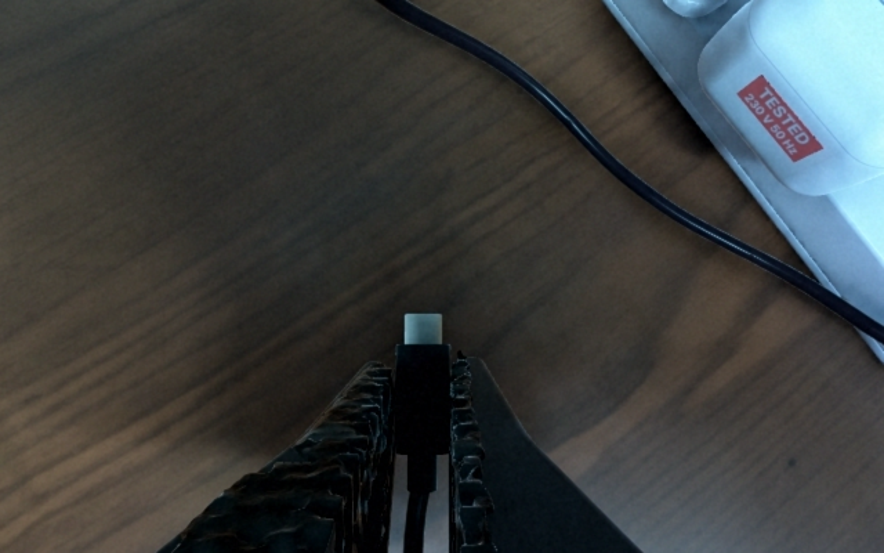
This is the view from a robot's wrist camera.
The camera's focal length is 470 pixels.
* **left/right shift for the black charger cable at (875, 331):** right by 123 mm
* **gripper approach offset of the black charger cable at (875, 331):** 29 mm
